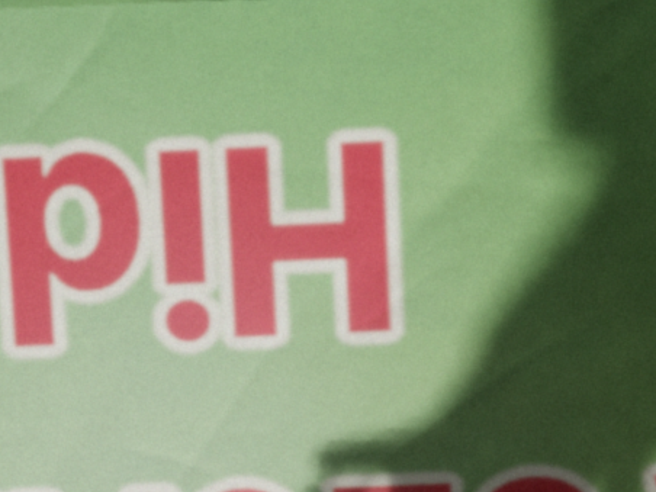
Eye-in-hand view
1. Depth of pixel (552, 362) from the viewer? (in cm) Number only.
20.6
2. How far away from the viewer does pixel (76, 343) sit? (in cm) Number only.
20.7
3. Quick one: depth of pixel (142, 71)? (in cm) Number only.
20.1
